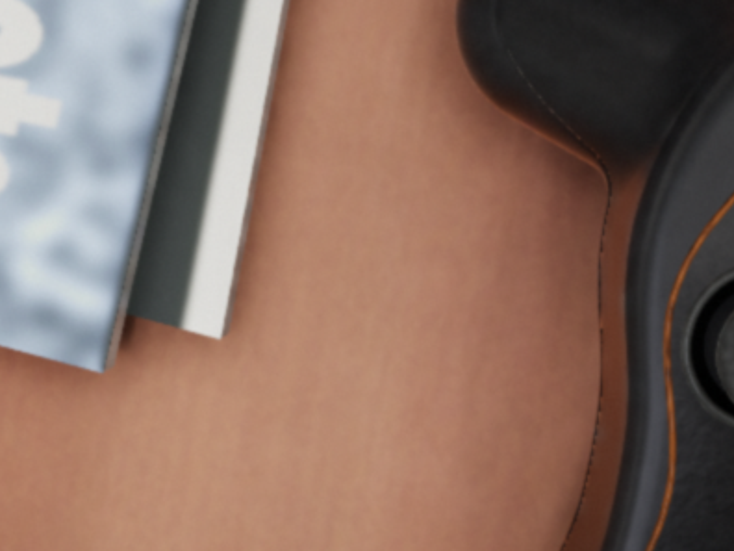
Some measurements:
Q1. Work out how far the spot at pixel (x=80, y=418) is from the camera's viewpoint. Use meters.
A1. 0.263m

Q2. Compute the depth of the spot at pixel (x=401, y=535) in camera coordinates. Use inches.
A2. 10.1in

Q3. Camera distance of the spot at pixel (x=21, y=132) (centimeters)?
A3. 24.7cm

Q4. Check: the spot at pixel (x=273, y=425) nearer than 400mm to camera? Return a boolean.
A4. True

